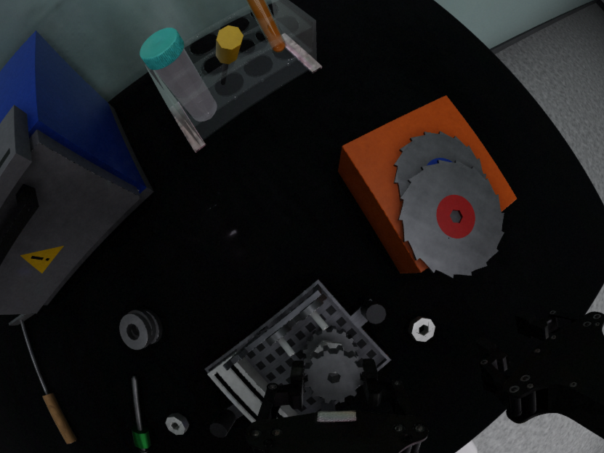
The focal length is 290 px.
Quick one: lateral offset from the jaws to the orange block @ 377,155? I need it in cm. right by 3.6 cm
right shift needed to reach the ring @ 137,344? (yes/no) no
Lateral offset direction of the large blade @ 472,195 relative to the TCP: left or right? right
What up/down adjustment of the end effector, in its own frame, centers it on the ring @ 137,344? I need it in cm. down by 2.1 cm
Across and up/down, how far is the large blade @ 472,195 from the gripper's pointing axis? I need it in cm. right by 11.2 cm and up by 11.8 cm
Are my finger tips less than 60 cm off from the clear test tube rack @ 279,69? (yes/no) yes
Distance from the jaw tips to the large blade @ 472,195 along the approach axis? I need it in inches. 1.8 in
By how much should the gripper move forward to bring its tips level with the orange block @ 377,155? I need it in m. 0.062 m
